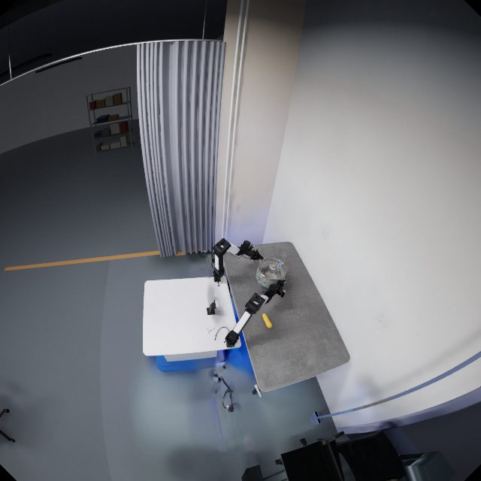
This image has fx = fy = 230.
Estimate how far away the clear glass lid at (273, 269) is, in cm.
194.2
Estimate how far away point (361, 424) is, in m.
1.250
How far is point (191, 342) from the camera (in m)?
1.490
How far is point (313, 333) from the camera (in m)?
1.636
